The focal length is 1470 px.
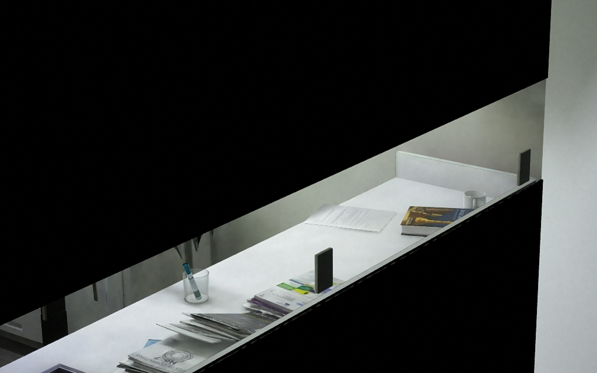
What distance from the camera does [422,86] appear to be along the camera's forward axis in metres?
4.49

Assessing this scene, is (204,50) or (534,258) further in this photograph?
(534,258)

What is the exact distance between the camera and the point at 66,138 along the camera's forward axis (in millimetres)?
3271

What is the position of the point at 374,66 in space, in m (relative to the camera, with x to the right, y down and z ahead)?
(0.219, -0.347, 4.250)

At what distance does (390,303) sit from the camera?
4.58m

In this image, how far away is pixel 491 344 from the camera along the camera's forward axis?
5214 mm

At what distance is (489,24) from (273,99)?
1.16 m

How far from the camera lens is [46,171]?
3.24m

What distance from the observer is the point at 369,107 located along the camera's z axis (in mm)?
4271

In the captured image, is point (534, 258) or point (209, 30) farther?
point (534, 258)

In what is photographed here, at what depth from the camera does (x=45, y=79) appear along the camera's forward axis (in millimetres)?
3184

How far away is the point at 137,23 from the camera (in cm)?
339.3

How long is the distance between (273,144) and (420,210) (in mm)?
1377

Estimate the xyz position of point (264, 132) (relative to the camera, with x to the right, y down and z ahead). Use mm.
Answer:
(-90, -142, 3872)

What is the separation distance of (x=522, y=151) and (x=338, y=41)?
1.30m

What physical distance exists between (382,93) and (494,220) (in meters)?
0.94

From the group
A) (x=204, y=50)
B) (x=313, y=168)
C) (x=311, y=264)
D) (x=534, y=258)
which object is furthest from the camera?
(x=534, y=258)
